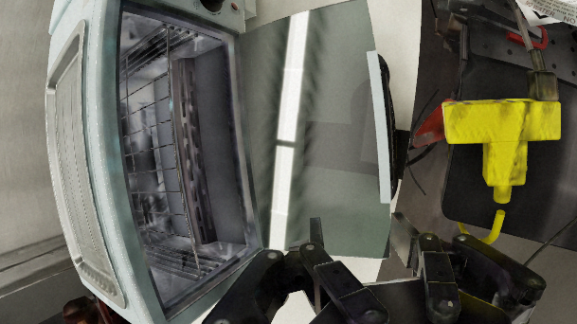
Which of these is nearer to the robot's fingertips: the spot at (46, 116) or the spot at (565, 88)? spot at (565, 88)
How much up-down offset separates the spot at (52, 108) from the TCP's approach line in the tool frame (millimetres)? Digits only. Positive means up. 107
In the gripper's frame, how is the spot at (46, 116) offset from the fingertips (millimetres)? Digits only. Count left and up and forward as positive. (313, 100, 31)
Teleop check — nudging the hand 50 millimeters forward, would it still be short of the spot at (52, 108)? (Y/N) N
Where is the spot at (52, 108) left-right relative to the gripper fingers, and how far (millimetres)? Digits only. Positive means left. 309
